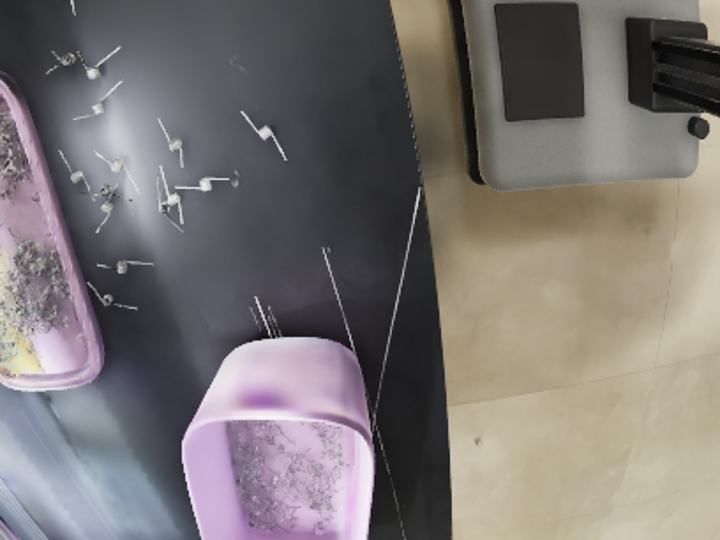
For this image, determine the depth of the large purple container at [272, 532]. In inches, please. Roughly is fine. Just the number.
Answer:
11
Let me know the depth of the point at [678, 237]. In inches, please. Roughly is fine. Just the number.
Answer:
46
Tell me: the point at [669, 445] or the point at [708, 62], which is nearer the camera?
Answer:
point at [708, 62]
The point at [237, 37] — depth (inches)? Roughly is fine. Just the number.
Answer:
6
Between the point at [678, 237] and the large purple container at [272, 532], what's the distance (inches)? Roughly is fine. Just the number.
Answer:
50
What's the spatial distance between the point at [293, 205] and the point at [669, 445] (inches)? Roughly is fine. Just the number.
Answer:
71
